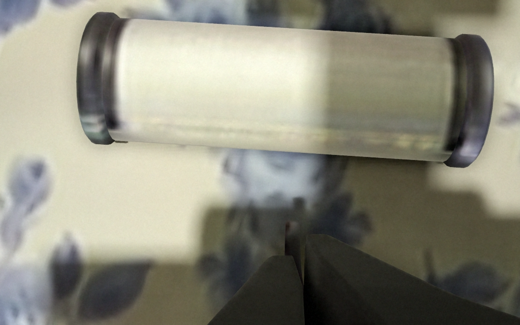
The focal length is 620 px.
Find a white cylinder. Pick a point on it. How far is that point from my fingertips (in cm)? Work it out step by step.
Where the fingertips would meet: pixel (297, 290), depth ≈ 7.8 cm
White cylinder: pixel (424, 96), depth ≈ 8.8 cm
Ahead = object depth - fingertip depth = 8.8 - 7.8 = 1.0 cm
Right of the fingertips ≈ 1.9 cm
Down from the fingertips ≈ -2.5 cm
Distance = √(ahead² + right² + down²) = √(1.0² + 1.9² + (-2.5)²) = 3.3 cm
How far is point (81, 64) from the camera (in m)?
0.09
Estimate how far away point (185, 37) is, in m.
0.09
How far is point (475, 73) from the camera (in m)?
0.09
